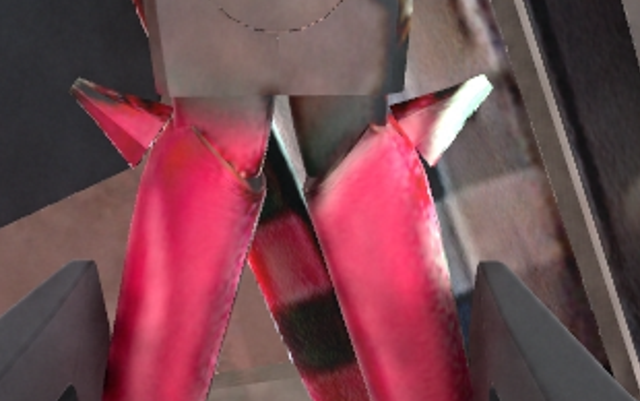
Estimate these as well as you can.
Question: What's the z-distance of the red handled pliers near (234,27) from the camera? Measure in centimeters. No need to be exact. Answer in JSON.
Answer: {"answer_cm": 9}

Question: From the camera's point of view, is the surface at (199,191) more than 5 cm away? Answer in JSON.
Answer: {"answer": true}

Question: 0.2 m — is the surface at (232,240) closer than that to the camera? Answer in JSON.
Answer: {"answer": true}

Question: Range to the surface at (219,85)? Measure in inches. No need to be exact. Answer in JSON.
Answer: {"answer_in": 4}

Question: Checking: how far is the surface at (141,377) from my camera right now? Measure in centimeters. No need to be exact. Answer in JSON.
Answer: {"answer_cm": 11}

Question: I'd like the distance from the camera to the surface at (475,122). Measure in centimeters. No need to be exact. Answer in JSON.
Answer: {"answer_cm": 25}

